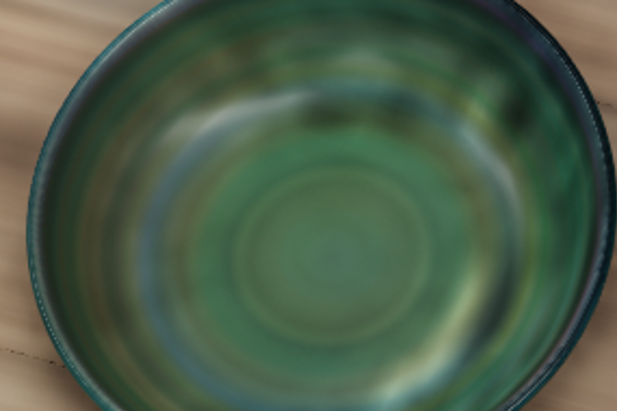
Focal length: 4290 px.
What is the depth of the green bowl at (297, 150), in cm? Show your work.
Physical size ≈ 20.7 cm
Edges: (25, 245), (614, 245)
Size in pixels = 614 − 25 = 589 px
Distance from the camera = focal length × physical size ÷ size in pixels = 4290 × 20.7 ÷ 589 = 150.8 cm
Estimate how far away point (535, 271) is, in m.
1.505
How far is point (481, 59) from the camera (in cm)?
152.7
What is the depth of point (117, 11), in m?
1.586
